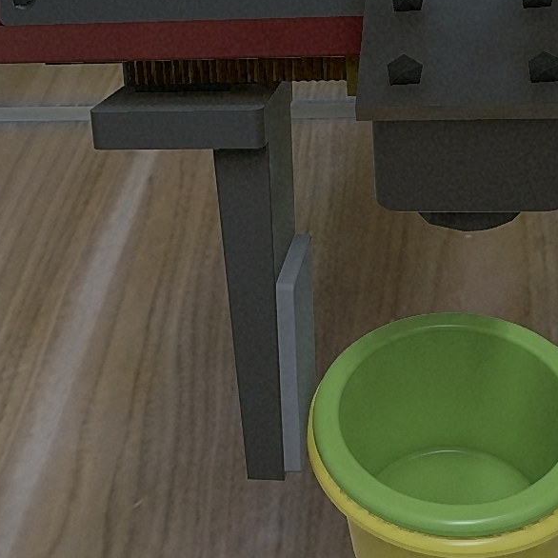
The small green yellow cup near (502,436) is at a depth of twenty-two centimetres.
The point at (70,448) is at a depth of forty-one centimetres.
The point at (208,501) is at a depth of thirty-nine centimetres.
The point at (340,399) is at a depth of twenty centimetres.
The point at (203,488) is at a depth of thirty-nine centimetres.
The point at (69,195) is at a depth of fifty-four centimetres.
